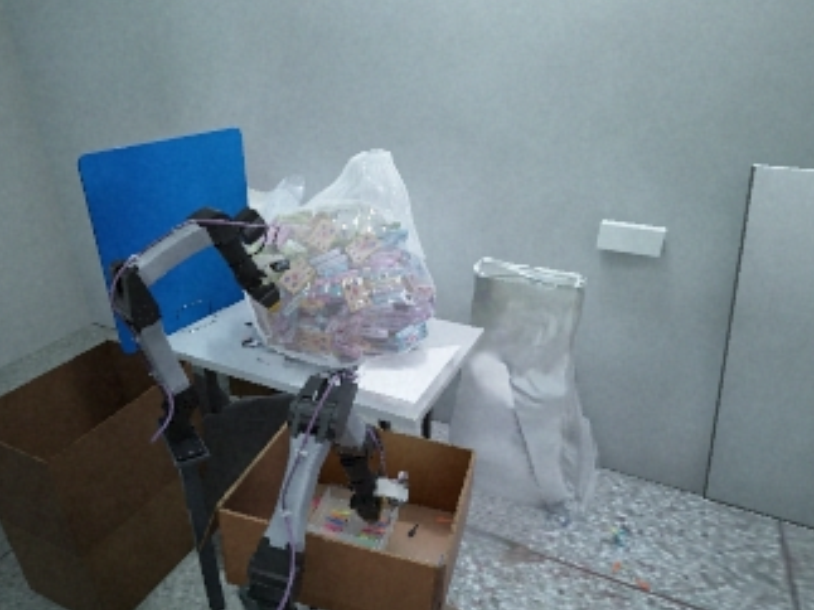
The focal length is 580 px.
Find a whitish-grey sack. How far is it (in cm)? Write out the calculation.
Position in the image: (497, 404)
Opposite edges: (516, 500), (552, 270)
Apparent size = sqrt((552 - 516)**2 + (500 - 270)**2) = 233 px
True size ~ 86.1 cm
Distance = focal length * true size / apparent size = 580 * 86.1 / 233 = 214.3 cm
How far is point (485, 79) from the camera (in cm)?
191.6
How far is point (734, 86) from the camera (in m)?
1.637
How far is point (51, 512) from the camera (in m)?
1.513
